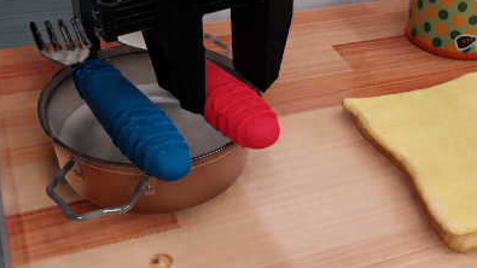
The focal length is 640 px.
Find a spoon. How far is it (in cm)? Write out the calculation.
Location: (231, 112)
Endpoints: (219, 132), (249, 87)
Size in the image = sqrt((249 - 219)^2 + (132 - 87)^2) = 54 px
Actual size ≈ 2.3 cm
Distance from the camera = focal length * actual size / size in the image = 640 * 2.3 / 54 = 27.3 cm
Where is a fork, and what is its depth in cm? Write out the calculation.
Location: (122, 122)
Endpoints: (93, 112), (128, 80)
Size in the image = sqrt((128 - 93)^2 + (112 - 80)^2) = 47 px
Actual size ≈ 2.0 cm
Distance from the camera = focal length * actual size / size in the image = 640 * 2.0 / 47 = 27.2 cm
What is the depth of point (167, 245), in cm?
27.0
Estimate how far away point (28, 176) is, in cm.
29.9
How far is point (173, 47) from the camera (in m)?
0.243
